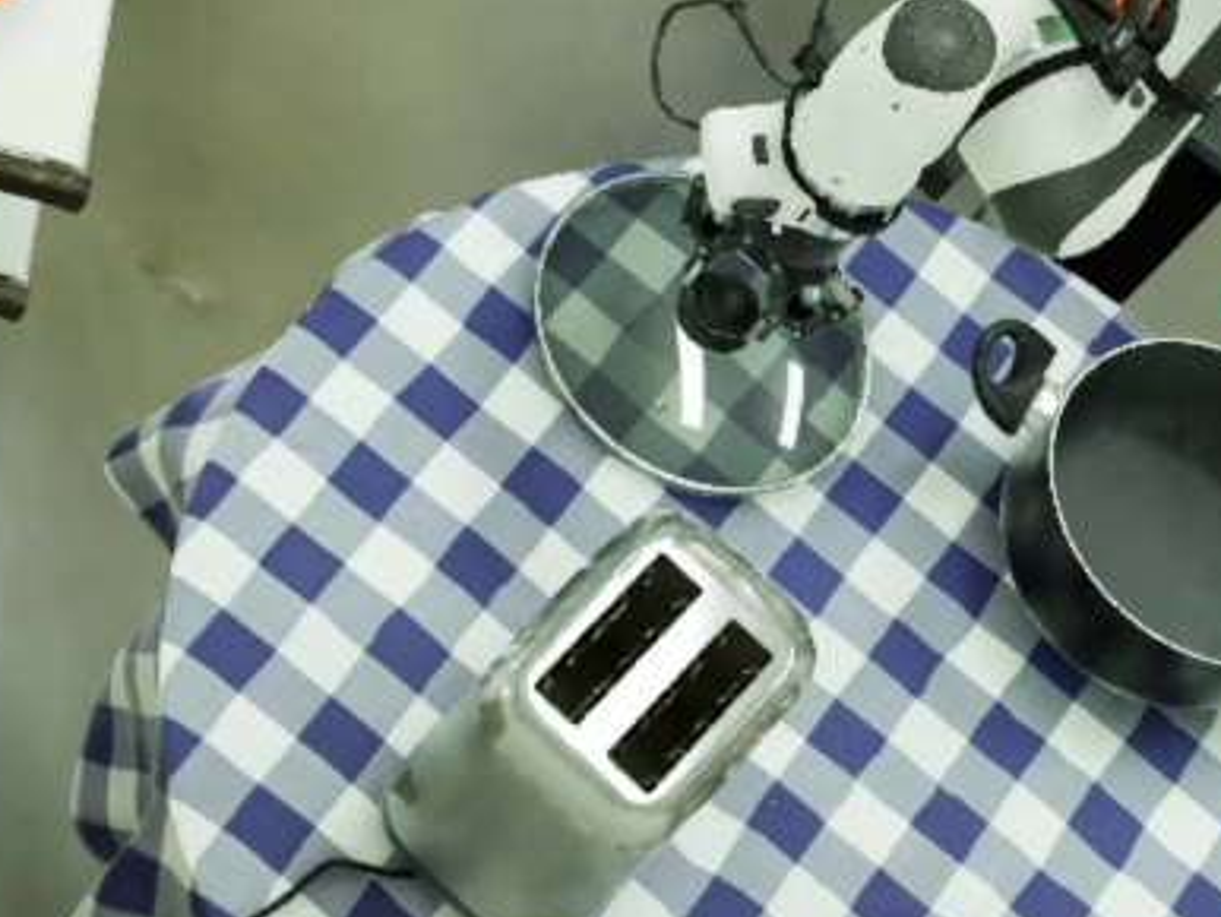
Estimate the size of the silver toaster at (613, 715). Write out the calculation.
Physical span ~ 27.9 cm
Opposite edges: (440, 896), (757, 566)
Apparent span = sqrt((757 - 440)**2 + (896 - 566)**2) = 458 px
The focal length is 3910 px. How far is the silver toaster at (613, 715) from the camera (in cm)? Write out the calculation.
Depth = focal length * physical span / apparent span = 3910 * 27.9 / 458 = 238.2 cm
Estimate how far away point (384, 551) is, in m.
2.498
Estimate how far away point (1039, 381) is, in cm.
261.1
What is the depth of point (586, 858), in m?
2.288
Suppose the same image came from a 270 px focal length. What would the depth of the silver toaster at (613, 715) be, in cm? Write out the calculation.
Depth = focal length * physical span / apparent span = 270 * 27.9 / 458 = 16.4 cm
